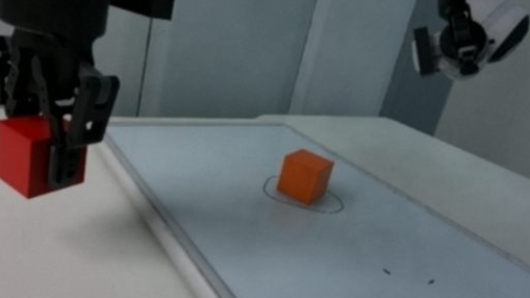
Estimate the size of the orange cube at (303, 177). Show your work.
Physical span: about 6.8 cm
Edge pixels: (294, 198), (314, 153)
Span in pixels = sqrt((314 - 294)^2 + (198 - 153)^2) = 49 px
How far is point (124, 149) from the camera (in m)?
0.53
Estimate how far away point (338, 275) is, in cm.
37.2
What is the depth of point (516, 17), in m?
0.74
